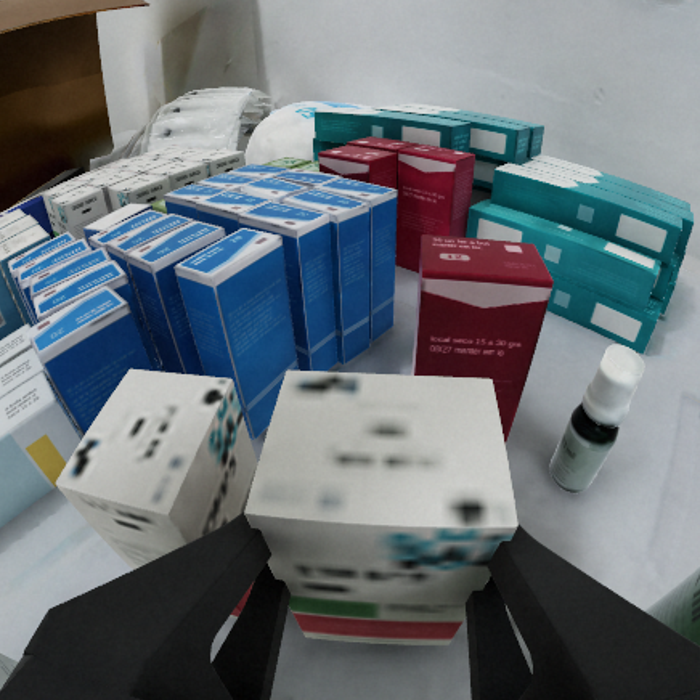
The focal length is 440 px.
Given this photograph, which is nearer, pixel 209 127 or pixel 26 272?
pixel 26 272

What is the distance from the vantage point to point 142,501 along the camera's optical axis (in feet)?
0.321

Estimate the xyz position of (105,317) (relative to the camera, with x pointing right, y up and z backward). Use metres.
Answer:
(-0.093, 0.013, -0.150)

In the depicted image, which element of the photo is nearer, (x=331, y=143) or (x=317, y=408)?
(x=317, y=408)

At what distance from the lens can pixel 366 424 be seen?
3.59 inches

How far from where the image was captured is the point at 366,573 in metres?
0.086

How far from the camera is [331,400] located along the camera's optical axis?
9.7cm

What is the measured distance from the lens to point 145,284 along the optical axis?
194 mm

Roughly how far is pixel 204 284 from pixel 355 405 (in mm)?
104

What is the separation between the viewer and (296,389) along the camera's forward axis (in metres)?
0.100

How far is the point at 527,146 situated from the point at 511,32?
268mm

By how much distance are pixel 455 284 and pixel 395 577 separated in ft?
0.344

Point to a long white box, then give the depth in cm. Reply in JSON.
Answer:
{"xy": [20, 461], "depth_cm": 17.8}

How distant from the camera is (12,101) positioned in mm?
521

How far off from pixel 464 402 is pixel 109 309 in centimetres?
13.5

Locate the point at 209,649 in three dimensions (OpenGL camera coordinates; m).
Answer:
(-0.022, -0.045, -0.054)

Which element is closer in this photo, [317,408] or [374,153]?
[317,408]

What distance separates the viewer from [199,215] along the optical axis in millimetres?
248
